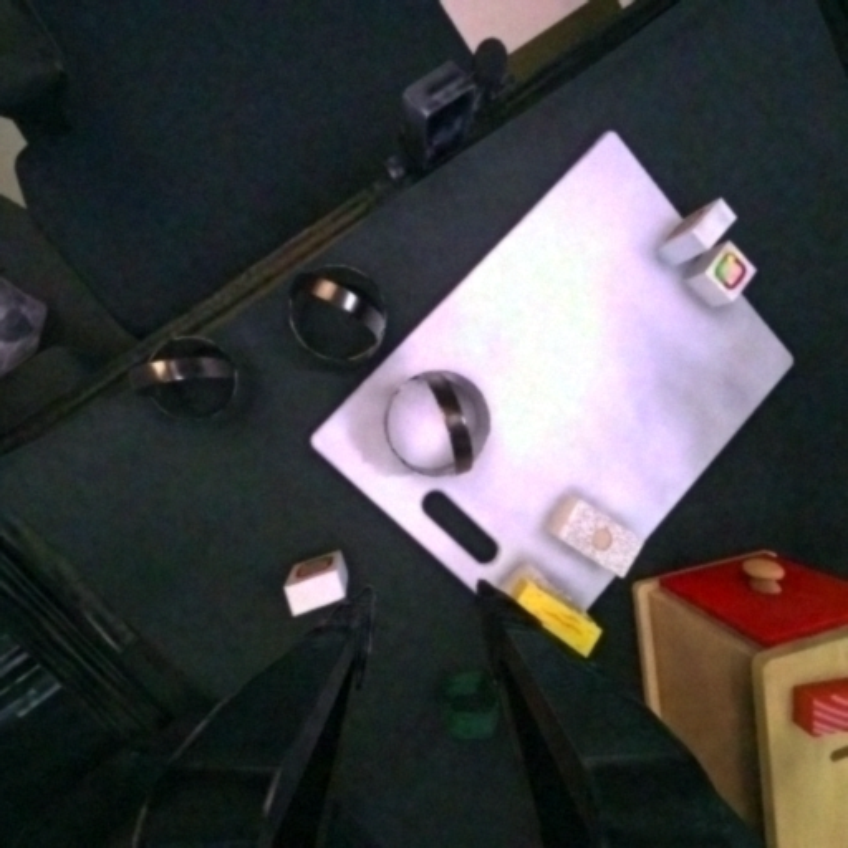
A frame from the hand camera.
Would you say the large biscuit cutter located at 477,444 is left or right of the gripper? Relative to the end effector, the large biscuit cutter located at 477,444 falls on the right.
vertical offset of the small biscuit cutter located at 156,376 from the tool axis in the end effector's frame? The up/down offset of the small biscuit cutter located at 156,376 from the tool axis, in the gripper's frame, is 2.3 inches up.
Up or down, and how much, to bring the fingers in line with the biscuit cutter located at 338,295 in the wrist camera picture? In the eye-in-hand camera, the up/down gap between the gripper's aim and the biscuit cutter located at 338,295 is 3.9 inches up.
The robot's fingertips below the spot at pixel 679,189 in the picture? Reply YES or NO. YES.
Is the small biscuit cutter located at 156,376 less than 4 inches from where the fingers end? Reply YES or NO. NO
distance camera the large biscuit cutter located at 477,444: The large biscuit cutter located at 477,444 is at a depth of 10.8 inches.
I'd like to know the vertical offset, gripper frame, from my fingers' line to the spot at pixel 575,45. The up/down offset of the spot at pixel 575,45 from the tool axis, in the end effector's frame, is 11.5 inches up.
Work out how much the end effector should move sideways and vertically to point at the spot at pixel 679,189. The horizontal and vertical correction to target the spot at pixel 679,189 is 8.9 inches to the right and 7.3 inches up.
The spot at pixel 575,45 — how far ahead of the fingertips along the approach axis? Looking down the gripper's axis, the fingertips are behind the spot at pixel 575,45 by 11.5 inches.
